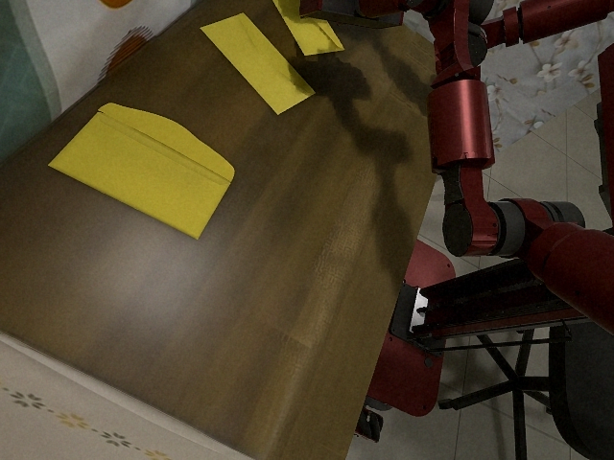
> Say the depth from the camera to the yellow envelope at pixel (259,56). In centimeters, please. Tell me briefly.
69.4 cm.
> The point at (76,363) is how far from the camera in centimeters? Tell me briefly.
Somewhere near 42.0 cm.
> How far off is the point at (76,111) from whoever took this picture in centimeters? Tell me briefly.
52.7 cm, roughly.
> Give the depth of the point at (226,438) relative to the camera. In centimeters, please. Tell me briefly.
Looks like 44.9 cm.
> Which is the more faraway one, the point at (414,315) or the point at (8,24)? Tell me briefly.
That would be the point at (414,315).
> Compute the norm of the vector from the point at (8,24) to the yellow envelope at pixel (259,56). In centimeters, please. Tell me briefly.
roughly 40.7 cm
